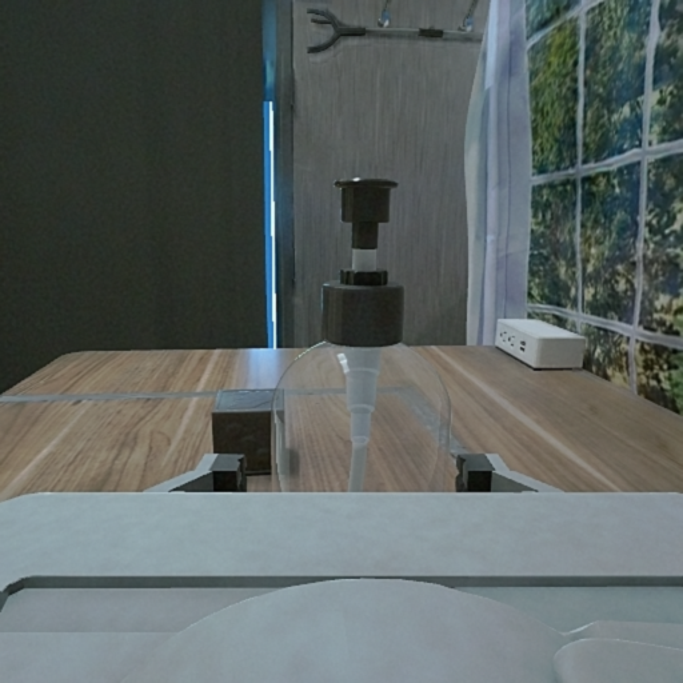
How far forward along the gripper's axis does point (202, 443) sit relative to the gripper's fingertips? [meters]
0.256 meters
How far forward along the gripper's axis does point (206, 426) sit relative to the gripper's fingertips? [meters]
0.296 meters
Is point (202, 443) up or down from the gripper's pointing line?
down
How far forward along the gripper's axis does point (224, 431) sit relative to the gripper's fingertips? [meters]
0.192 meters
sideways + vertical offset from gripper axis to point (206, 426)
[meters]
0.135 meters to the left and 0.095 meters down
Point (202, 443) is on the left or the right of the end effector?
left
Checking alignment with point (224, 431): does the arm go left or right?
left
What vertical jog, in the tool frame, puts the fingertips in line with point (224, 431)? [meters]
0.060 meters down
